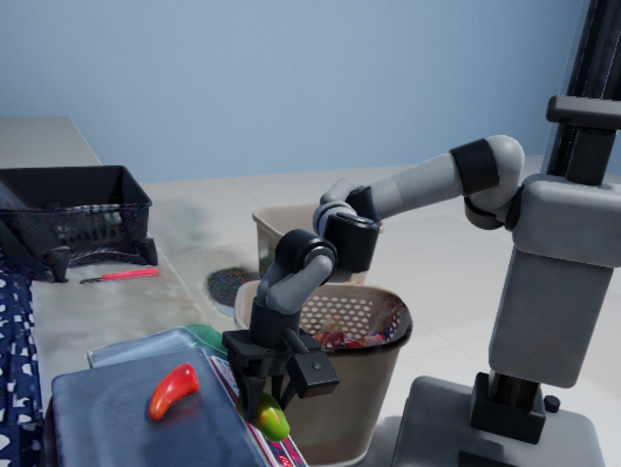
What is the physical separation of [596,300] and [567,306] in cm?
5.0

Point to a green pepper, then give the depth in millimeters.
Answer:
[264,418], 588 millimeters

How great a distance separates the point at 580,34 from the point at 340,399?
907mm

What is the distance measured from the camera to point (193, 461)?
622 millimetres

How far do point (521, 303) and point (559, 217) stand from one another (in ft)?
0.627

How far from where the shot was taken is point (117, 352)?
97.3 cm

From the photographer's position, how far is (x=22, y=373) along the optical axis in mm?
902

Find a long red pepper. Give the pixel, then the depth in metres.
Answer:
(162, 397), 0.694 metres

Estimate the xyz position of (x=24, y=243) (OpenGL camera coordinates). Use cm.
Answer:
(-65.7, -2.3, -117.5)

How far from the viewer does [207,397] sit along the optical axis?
28.87 inches

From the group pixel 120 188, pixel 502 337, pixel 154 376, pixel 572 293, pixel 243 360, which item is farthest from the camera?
pixel 120 188

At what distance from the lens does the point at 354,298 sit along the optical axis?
1433 millimetres

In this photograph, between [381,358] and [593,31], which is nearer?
[593,31]

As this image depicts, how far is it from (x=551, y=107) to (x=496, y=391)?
662mm

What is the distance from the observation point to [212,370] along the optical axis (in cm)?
79.2

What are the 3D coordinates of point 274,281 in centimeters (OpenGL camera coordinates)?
(-4.0, -5.4, -57.8)

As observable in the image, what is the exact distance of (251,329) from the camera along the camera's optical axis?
57.6 cm

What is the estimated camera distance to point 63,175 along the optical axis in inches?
59.76

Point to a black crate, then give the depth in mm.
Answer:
(54, 207), 1506 mm
